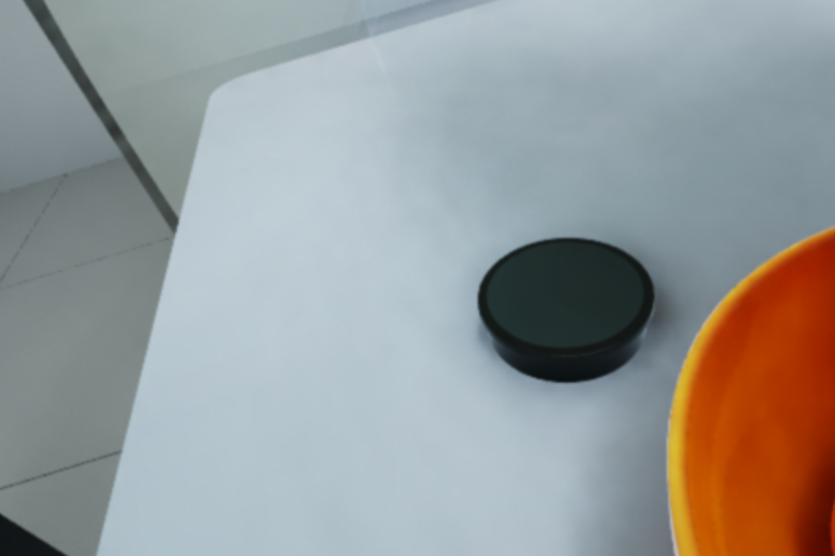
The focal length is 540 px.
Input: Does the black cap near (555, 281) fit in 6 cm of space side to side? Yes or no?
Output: Yes
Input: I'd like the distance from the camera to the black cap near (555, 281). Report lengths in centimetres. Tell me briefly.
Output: About 15.0 cm from the camera.
